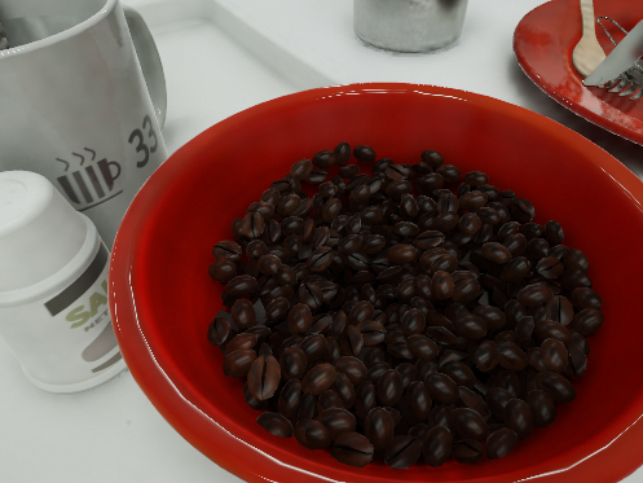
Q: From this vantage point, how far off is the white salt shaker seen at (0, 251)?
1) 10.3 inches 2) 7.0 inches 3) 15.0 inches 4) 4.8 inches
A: 4)
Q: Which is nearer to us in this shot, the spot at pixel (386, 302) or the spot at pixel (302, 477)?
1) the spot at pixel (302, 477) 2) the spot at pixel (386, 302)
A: 1)
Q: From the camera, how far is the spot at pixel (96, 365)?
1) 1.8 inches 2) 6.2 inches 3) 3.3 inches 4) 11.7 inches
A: 2)
